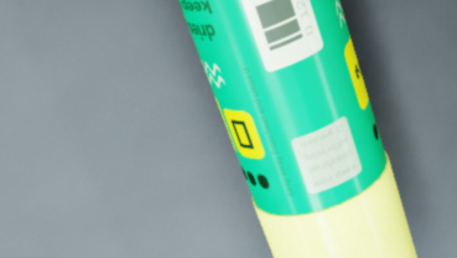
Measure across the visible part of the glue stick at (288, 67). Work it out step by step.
Actual size: about 2.9 cm
Edges: (214, 96), (352, 43)
Apparent size = sqrt((352 - 214)^2 + (96 - 43)^2) = 148 px
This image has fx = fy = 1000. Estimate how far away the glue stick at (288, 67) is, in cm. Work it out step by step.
Depth = focal length * actual size / apparent size = 1000 * 2.9 / 148 = 19.6 cm
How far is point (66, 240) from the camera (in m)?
0.242
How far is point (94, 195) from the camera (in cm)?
23.6
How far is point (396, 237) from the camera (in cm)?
21.3
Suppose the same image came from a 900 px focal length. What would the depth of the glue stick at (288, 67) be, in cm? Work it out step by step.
Depth = focal length * actual size / apparent size = 900 * 2.9 / 148 = 17.6 cm
